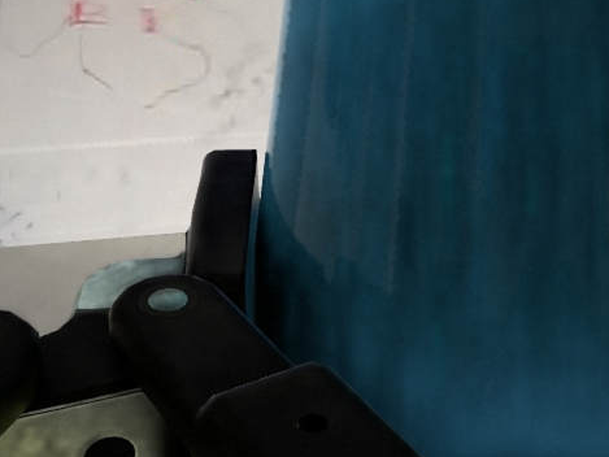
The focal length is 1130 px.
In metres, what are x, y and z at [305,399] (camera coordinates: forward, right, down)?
(0.091, 0.000, 0.014)

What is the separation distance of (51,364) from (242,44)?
124.2 centimetres

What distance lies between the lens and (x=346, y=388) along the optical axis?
0.09 metres

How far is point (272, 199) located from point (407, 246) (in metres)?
0.02

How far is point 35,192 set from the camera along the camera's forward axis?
131.3cm

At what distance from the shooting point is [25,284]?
446 millimetres

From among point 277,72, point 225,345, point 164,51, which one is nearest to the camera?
point 225,345

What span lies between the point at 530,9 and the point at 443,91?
1.1 centimetres

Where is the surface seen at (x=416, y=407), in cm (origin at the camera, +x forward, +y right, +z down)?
(11.5, 1.1, 1.8)

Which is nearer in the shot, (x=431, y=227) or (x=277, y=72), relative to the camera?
(x=431, y=227)

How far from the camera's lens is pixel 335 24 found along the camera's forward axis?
0.12 m

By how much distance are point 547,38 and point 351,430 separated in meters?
0.04

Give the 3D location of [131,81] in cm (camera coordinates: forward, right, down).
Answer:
(131.2, -20.0, -17.1)

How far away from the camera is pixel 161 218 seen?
1.35m

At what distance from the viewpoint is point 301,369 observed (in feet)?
0.31

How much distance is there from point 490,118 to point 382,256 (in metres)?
0.02

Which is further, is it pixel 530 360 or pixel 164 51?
pixel 164 51

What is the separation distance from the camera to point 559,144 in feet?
0.36

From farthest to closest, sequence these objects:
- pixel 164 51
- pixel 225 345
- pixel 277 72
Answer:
pixel 164 51, pixel 277 72, pixel 225 345

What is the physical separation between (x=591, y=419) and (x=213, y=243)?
4.6 centimetres

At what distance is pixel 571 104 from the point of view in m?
0.11

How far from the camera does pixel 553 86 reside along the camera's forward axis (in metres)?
0.11

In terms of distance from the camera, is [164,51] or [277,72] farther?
[164,51]
